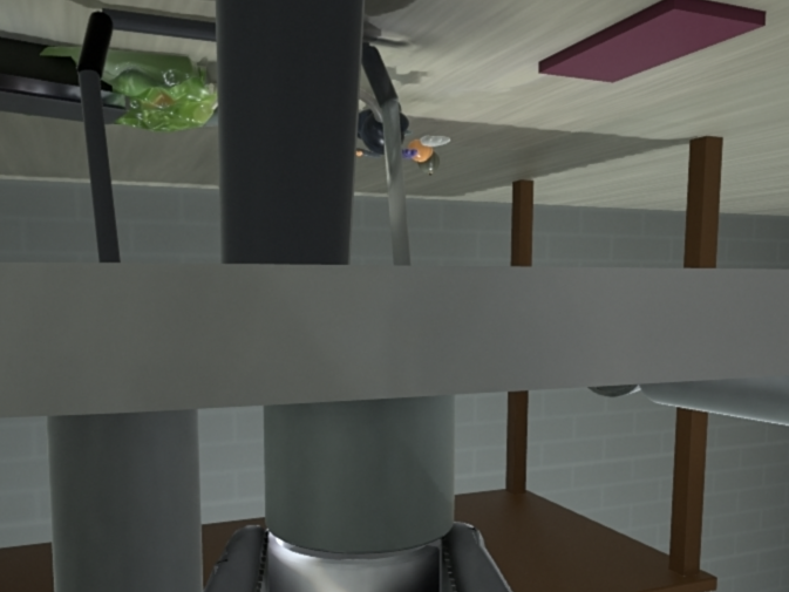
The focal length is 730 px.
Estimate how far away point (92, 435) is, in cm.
11.9
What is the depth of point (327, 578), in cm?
9.1
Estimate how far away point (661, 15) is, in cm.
59.2
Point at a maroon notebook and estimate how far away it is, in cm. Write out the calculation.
Position in the image: (643, 50)
Edges: (547, 74), (733, 4)
Size in pixels = √((733 - 547)² + (74 - 4)²) = 199 px
Physical size ≈ 19.0 cm
Depth = focal length × physical size / size in pixels = 730 × 19.0 / 199 = 69.7 cm
